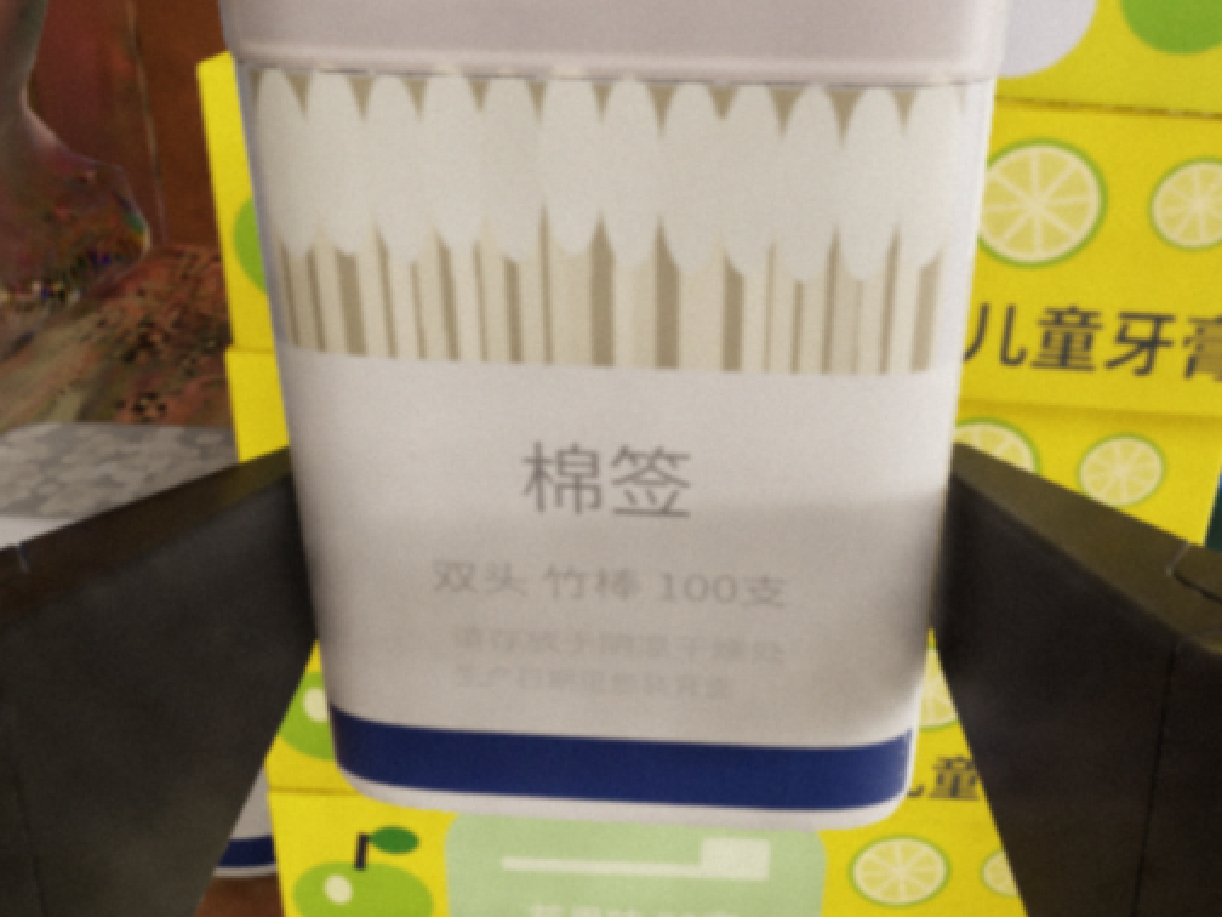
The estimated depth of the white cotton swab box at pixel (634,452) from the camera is 10 centimetres.
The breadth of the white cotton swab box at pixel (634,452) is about 5 centimetres.
